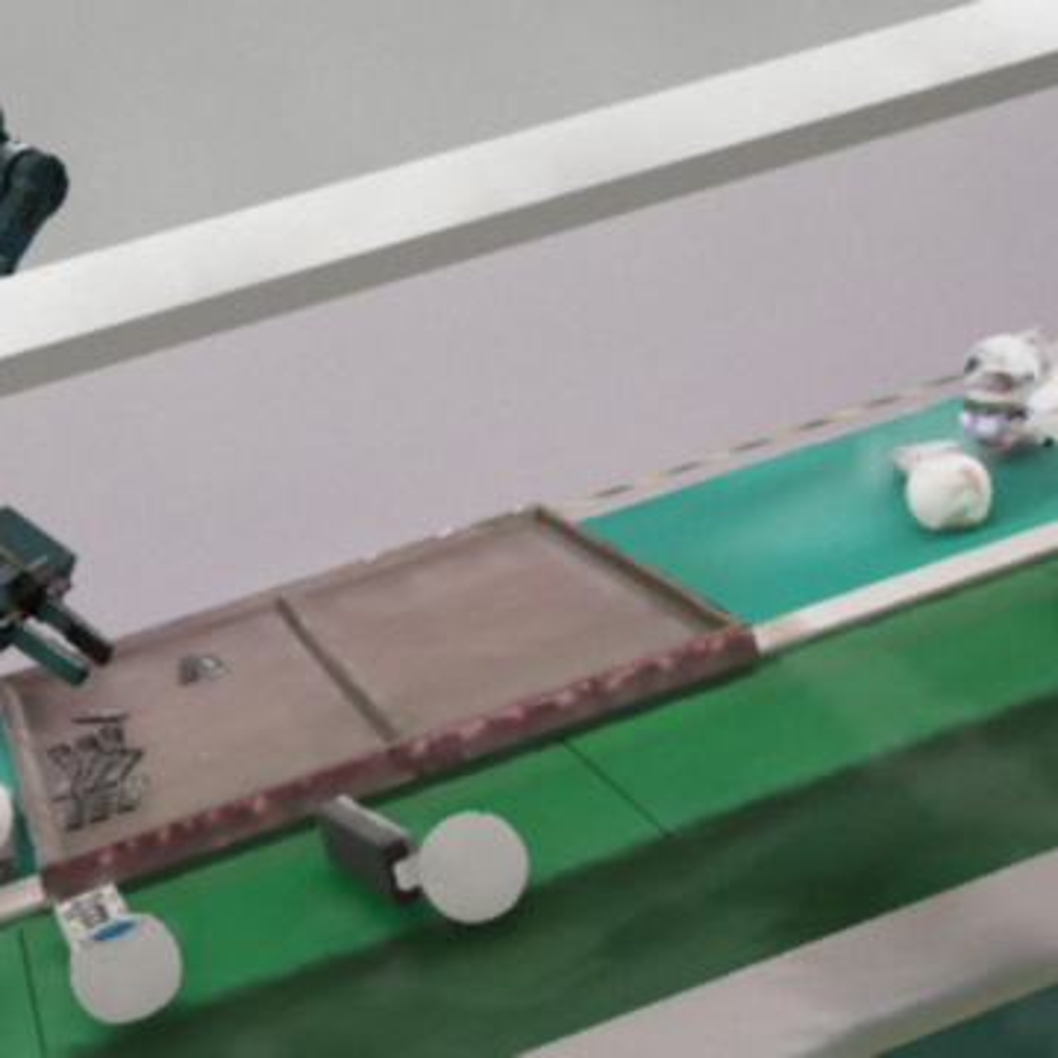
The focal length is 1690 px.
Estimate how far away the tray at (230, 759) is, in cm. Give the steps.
Physical span ≈ 54.7 cm
Edges: (21, 792), (657, 570)
Apparent span = √((657 − 21)² + (792 − 570)²) = 674 px
Depth = focal length × physical span / apparent span = 1690 × 54.7 / 674 = 137.2 cm
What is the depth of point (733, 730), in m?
1.169
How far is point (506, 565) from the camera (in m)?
1.539
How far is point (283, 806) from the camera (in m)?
1.180
